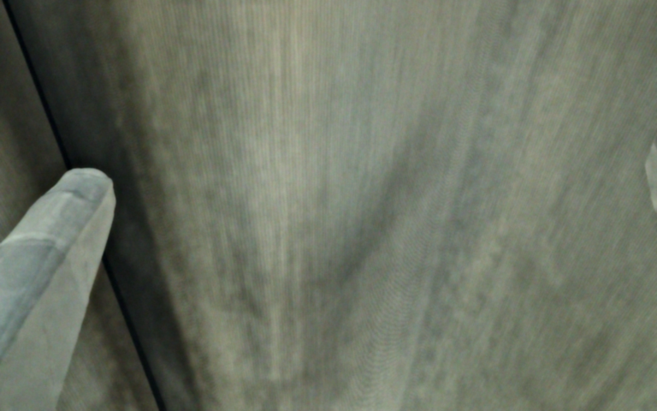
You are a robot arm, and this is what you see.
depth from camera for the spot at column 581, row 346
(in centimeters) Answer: 35.3 cm
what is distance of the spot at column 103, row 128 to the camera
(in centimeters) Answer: 25.3 cm
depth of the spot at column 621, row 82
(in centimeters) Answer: 26.3 cm
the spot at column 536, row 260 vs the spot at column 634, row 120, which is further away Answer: the spot at column 536, row 260
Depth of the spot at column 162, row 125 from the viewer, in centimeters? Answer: 17.5 cm
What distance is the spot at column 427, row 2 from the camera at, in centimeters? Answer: 19.4 cm
